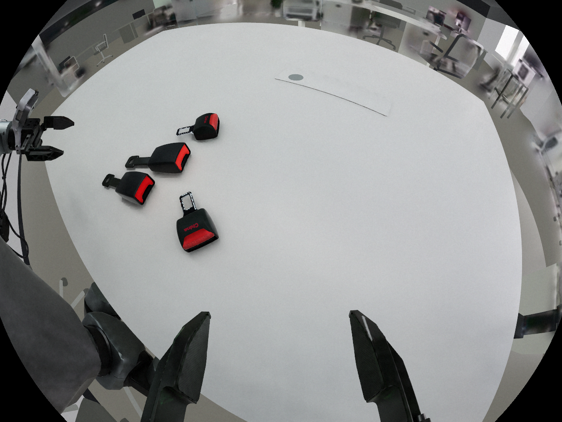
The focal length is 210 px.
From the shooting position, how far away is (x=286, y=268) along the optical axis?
25.6 centimetres

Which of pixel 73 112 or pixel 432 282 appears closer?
pixel 432 282

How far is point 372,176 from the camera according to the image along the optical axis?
1.035 ft

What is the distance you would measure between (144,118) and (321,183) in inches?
18.63

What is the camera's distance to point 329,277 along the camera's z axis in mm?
249

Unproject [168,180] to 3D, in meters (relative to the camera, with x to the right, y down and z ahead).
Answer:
(-0.197, -0.053, 0.323)

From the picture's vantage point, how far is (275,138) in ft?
1.17

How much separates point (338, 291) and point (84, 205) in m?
0.52

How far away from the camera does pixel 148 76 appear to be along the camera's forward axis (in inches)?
21.65

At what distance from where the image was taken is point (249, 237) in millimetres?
275

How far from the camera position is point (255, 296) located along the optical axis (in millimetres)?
241

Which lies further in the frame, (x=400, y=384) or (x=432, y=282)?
(x=432, y=282)

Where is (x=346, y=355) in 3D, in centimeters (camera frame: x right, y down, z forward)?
(8.0, 17.8, 20.3)

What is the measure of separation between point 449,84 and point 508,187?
507mm

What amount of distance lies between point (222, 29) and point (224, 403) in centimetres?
135.9

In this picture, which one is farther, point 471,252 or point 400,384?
point 471,252

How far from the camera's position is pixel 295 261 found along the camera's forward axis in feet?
0.85
